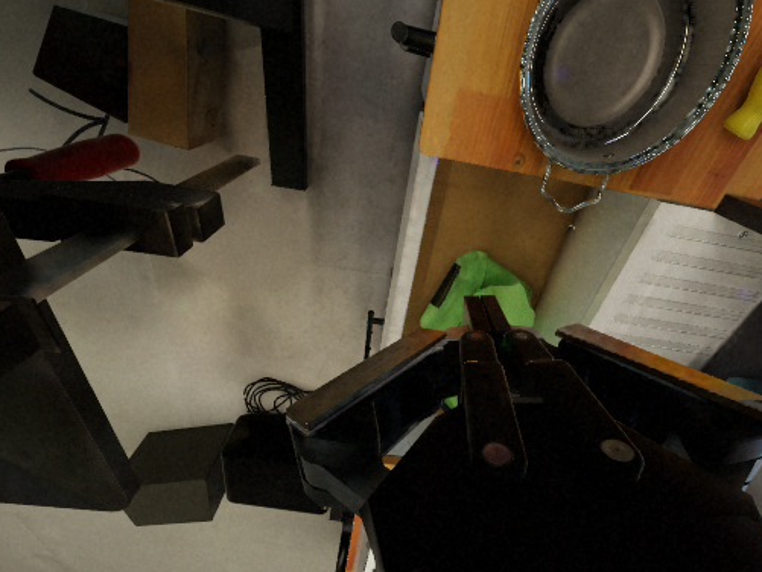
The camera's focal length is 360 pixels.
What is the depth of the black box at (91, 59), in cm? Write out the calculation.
Physical size ≈ 14.3 cm
Opposite edges: (79, 98), (106, 13)
Size in pixels = √((106 - 79)² + (98 - 13)²) = 89 px
Depth = focal length · physical size / size in pixels = 360 · 14.3 / 89 = 57.8 cm
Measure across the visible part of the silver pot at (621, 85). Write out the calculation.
Physical size ≈ 9.8 cm
Opposite edges: (518, 88), (723, 88)
Size in pixels = 723 - 518 = 205 px
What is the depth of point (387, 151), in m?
0.734
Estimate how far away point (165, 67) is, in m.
0.546
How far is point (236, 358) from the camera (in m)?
1.068
